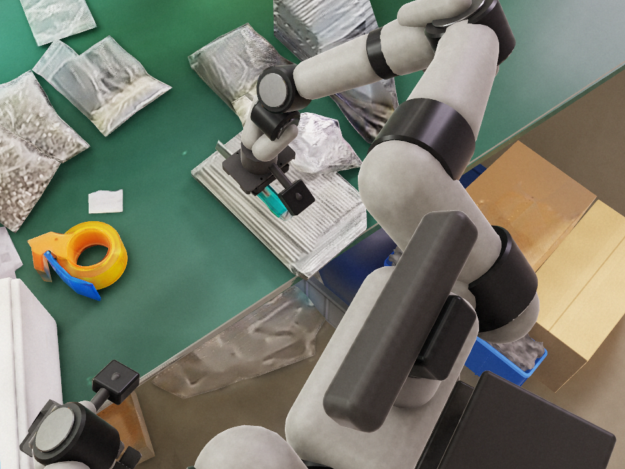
### Which one is less deep in the scene, point (363, 175) or point (385, 102)?
point (363, 175)

### From where this photo was taken, how far away is point (250, 161)?
1.13 metres

### Estimate the distance that separates the orange tape dispenser at (68, 267) and point (363, 175).
0.72 metres

### Depth-wise, which is further back, point (282, 354) or point (336, 168)?
point (282, 354)

### At what distance from the camera does the orange tape dispenser at (68, 267) appear?
1.23 metres

### Along the viewing direction, how far away is point (374, 137)?
1.37 metres

### Give the depth of point (192, 378) relative to the camera.
1.93 metres

